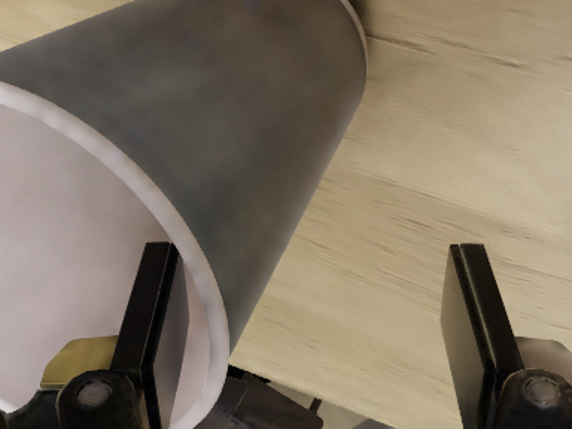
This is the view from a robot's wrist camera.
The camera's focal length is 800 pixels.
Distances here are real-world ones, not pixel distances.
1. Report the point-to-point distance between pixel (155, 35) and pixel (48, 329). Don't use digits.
eighty-three millimetres
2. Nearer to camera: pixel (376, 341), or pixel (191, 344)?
pixel (191, 344)
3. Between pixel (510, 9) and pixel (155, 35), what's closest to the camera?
pixel (155, 35)
